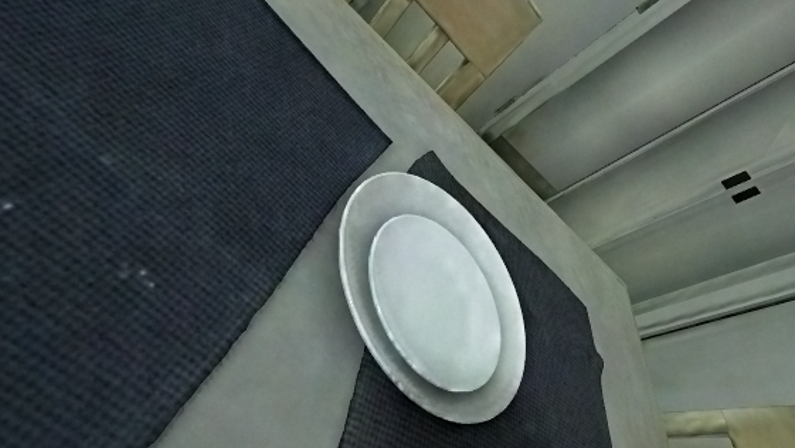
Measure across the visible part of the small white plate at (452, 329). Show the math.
True span ≈ 13.7 cm
Edge pixels: (392, 218), (477, 388)
Span in the image = sqrt((477 - 392)^2 + (388 - 218)^2) = 190 px
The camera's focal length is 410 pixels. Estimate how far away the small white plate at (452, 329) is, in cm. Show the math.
Distance from the camera = focal length * true span / span in the image = 410 * 13.7 / 190 = 29.6 cm
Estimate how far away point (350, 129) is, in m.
0.349
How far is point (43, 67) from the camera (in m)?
0.198
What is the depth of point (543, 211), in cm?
59.1
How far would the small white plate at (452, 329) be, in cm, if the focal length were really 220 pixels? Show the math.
Distance from the camera = focal length * true span / span in the image = 220 * 13.7 / 190 = 15.9 cm
